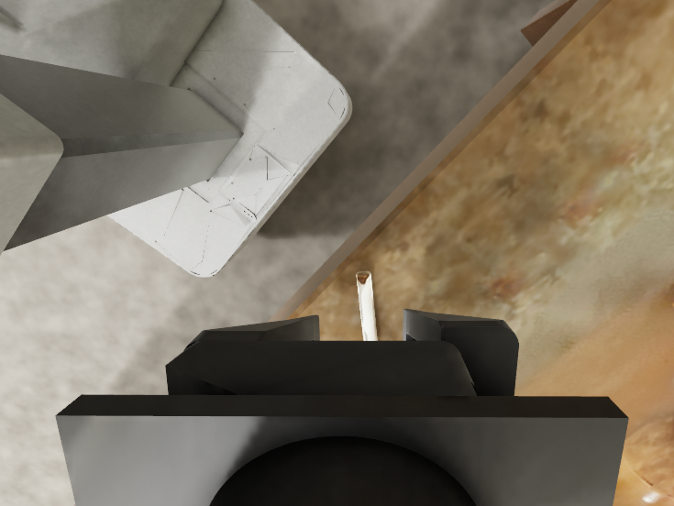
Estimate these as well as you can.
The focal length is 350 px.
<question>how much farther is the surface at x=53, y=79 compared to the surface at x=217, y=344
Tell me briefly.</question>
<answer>267 mm, approximately.</answer>
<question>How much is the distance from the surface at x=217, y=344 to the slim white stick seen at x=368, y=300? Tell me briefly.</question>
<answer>Approximately 101 mm.</answer>
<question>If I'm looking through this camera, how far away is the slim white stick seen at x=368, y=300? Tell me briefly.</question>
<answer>Estimated at 184 mm.</answer>
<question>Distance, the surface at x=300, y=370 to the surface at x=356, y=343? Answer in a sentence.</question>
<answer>That's roughly 15 mm.</answer>
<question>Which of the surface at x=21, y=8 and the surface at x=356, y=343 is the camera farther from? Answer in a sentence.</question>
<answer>My answer is the surface at x=21, y=8.</answer>
